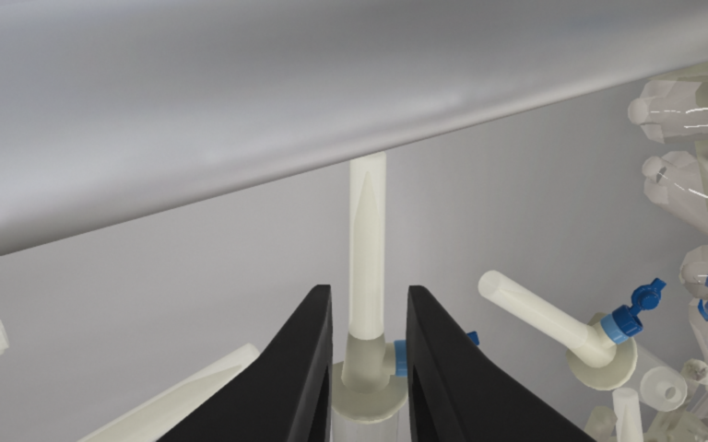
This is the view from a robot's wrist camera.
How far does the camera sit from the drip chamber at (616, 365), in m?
Estimated at 0.153 metres.
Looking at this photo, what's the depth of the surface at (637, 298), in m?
Looks like 0.148 metres.
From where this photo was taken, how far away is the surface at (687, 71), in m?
The camera is 0.121 metres from the surface at (687, 71).
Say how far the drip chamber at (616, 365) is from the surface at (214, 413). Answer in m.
0.118 metres
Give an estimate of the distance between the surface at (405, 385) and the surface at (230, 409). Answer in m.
I get 0.061 metres.
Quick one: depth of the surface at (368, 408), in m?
Depth: 0.118 metres.
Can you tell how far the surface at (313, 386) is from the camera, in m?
It's 0.084 metres away.
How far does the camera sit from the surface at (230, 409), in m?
Roughly 0.069 metres.
